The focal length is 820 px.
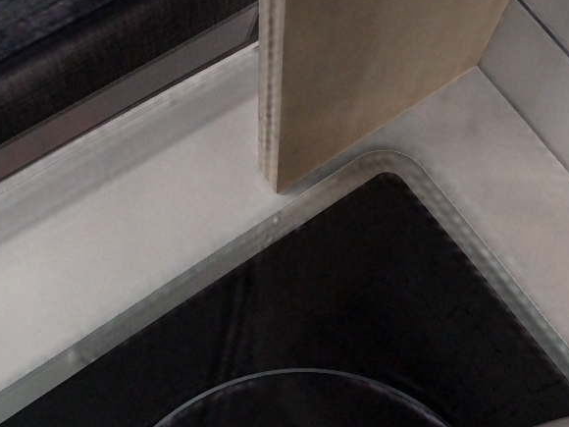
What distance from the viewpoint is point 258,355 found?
0.208m

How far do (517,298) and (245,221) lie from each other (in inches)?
3.02

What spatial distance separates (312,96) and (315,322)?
60 millimetres

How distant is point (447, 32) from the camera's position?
20.6cm

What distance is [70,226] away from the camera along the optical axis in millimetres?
223

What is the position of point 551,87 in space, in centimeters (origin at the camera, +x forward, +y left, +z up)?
(22.0, -7.3, 3.4)

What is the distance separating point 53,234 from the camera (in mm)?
222

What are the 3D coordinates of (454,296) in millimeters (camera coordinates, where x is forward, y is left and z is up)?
(215, -45, -22)

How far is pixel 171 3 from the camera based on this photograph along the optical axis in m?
0.355

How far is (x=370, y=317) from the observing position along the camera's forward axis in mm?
212

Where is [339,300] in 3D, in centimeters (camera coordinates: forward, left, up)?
(21.4, -1.5, -2.3)

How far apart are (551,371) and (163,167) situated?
119 millimetres

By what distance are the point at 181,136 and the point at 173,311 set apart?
0.052 meters

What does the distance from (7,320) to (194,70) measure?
0.087m

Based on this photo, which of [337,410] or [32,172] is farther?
[32,172]

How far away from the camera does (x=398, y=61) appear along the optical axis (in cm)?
20.2

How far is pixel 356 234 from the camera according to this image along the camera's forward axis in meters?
0.221

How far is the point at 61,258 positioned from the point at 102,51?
0.514ft

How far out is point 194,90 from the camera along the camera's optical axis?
0.784ft
